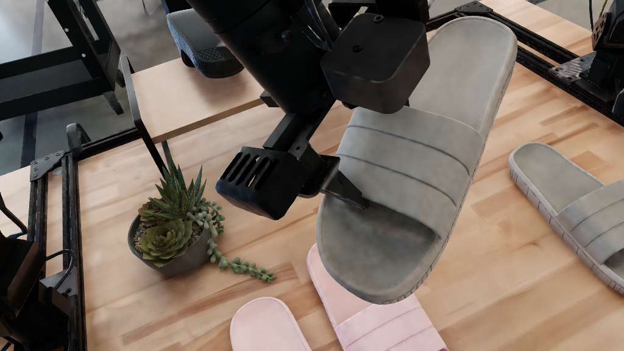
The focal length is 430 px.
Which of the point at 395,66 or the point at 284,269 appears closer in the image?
the point at 395,66

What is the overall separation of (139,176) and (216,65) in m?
0.294

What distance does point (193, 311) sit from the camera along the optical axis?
564 millimetres

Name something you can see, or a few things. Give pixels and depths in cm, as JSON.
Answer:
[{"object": "potted plant", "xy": [151, 234], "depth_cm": 56.5}, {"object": "grey slide", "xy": [593, 215], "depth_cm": 51.1}]

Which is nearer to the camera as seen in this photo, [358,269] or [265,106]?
[358,269]

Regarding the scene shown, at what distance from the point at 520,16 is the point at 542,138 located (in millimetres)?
401

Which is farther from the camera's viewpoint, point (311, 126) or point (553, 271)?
point (553, 271)

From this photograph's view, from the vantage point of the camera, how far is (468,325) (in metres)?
0.501

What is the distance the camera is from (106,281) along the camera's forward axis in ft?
2.023

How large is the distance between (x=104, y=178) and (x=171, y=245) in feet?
0.989

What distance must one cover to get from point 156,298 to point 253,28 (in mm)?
477

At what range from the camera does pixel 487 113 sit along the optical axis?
0.323 meters

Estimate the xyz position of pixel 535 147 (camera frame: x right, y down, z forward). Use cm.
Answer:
(33.0, -4.2, 63.9)

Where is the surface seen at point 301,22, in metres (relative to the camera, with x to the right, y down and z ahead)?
(-0.005, -0.073, 0.207)

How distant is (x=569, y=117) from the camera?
28.09 inches

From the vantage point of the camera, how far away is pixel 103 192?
0.748 m

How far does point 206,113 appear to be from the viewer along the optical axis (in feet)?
2.018

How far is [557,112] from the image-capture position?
28.57 inches
